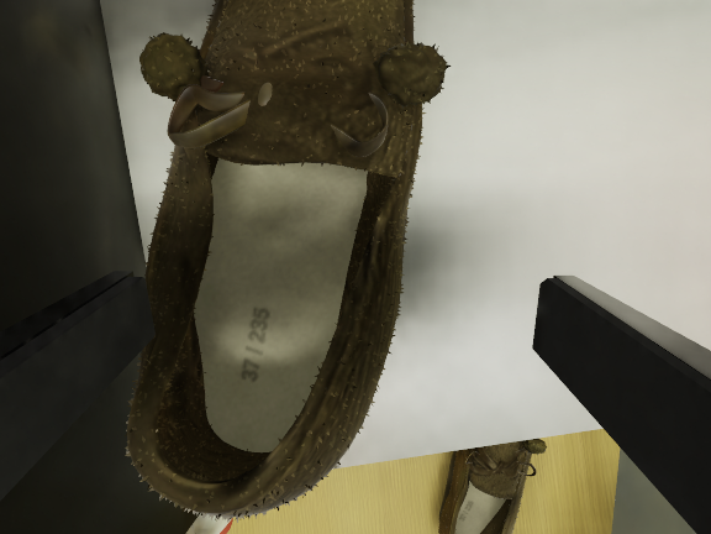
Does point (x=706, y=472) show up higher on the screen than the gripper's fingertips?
No.

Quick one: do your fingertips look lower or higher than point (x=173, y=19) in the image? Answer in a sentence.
The fingertips are lower in the image.

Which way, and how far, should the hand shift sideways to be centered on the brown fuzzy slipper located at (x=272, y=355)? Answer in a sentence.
The lateral offset of the brown fuzzy slipper located at (x=272, y=355) from the gripper fingertips is 2.9 centimeters left.

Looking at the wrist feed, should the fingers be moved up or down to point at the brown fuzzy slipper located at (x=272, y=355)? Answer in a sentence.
For the fingers to point right at the brown fuzzy slipper located at (x=272, y=355), the wrist-cam view says move down.

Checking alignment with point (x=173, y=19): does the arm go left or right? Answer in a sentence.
Measured against the claw, point (x=173, y=19) lies left.

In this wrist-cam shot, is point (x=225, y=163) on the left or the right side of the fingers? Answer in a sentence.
To center on point (x=225, y=163), the arm must translate left.

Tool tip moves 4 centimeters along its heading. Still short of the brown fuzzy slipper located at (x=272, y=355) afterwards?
yes

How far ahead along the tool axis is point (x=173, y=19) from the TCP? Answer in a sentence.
The forward distance from the fingertips along the gripper's pointing direction to point (x=173, y=19) is 15.3 centimeters.

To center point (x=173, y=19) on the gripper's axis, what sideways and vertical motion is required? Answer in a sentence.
In the tool frame, pointing the fingers straight at point (x=173, y=19) calls for a shift of 8.9 centimeters left and 9.2 centimeters up.

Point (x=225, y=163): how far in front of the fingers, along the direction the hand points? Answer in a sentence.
Depth-wise, along the approach, point (x=225, y=163) lies in front of the fingers by 9.6 centimeters.

